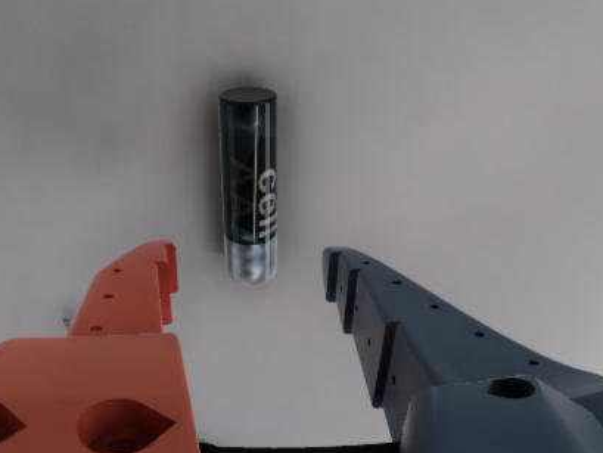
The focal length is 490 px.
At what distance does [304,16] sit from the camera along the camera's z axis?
10.8 cm

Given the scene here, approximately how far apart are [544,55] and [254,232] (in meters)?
0.095

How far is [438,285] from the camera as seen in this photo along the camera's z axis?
0.159 meters

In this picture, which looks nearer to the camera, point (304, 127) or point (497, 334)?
point (497, 334)

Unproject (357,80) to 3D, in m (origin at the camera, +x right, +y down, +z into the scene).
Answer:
(0.015, -0.036, 0.118)

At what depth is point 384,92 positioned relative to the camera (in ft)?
0.396

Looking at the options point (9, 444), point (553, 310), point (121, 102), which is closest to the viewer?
point (9, 444)

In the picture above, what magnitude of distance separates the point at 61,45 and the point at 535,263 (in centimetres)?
16.5

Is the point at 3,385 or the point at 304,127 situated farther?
the point at 304,127

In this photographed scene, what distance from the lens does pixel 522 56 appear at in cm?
12.1

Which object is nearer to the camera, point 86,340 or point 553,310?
point 86,340

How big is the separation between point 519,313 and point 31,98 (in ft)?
0.590

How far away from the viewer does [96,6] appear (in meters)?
0.099

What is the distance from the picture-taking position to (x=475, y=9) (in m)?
0.112

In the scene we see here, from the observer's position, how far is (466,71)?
4.76 inches

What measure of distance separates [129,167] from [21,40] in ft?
0.144

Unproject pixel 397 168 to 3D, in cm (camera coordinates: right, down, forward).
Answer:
(2.7, -1.6, 13.3)

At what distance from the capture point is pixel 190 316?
151 mm

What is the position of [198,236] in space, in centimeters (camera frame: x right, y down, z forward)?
(-2.9, 0.3, 13.6)

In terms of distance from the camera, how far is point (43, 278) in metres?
0.137

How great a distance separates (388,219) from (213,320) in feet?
0.208

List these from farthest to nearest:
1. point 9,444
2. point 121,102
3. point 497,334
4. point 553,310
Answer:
point 553,310 → point 121,102 → point 497,334 → point 9,444
